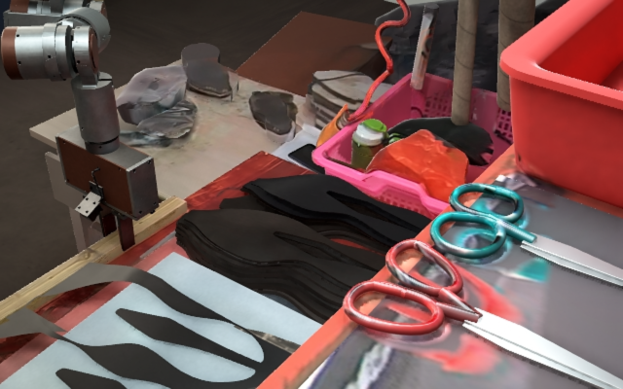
Tell me if the spot at column 76, row 382 is farther away than the red scissors at column 483, row 325.
yes
How far is the white cutting board at column 231, row 337 located from the red scissors at column 483, row 325? No need to be exact.
0.52 m
I'm trying to figure out how much farther back the grey bag at column 160, row 94 is than the sole at column 344, row 293. Any idea? No need to be exact.
0.72 m
